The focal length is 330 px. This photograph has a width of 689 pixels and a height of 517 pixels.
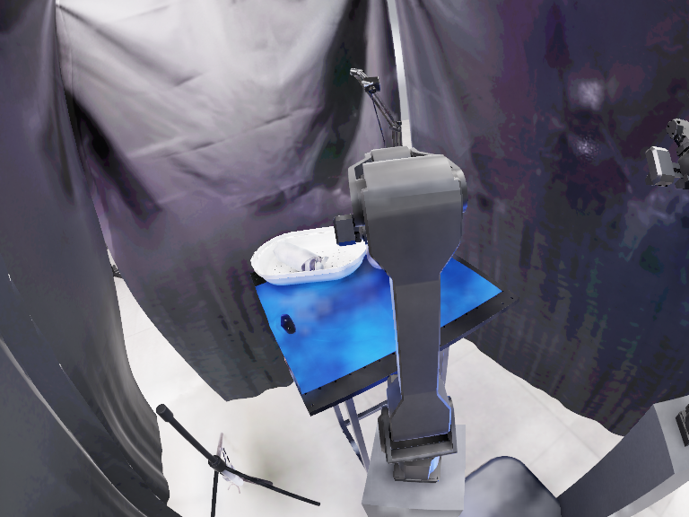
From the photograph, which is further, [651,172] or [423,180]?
[651,172]

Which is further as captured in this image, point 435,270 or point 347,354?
point 347,354

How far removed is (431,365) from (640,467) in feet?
1.729

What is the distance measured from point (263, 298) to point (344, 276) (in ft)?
0.692

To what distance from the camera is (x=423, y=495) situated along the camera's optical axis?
1.163ft

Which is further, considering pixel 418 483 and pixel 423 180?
pixel 418 483

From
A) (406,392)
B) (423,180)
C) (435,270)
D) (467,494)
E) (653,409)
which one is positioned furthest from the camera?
(467,494)

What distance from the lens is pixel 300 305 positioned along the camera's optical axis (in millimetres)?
746

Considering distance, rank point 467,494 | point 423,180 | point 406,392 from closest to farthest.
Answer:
point 423,180 < point 406,392 < point 467,494

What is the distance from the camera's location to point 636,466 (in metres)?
0.336

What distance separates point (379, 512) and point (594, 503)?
21.31 inches

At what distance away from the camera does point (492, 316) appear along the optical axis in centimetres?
61.6

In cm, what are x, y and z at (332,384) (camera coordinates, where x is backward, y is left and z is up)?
(-54.7, 2.1, -22.3)

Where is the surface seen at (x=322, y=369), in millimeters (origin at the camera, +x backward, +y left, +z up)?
(-578, 41, -205)

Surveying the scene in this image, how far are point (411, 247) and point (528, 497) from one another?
3.040ft

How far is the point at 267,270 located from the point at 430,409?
2.180 feet

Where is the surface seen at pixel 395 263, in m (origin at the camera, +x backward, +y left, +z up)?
(-0.237, -0.037, -0.004)

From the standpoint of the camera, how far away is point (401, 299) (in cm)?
25.5

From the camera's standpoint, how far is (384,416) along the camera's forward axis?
34.2 cm

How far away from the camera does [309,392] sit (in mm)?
539

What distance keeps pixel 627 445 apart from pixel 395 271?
637mm

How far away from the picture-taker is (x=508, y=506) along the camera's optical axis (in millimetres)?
639

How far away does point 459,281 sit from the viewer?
725mm
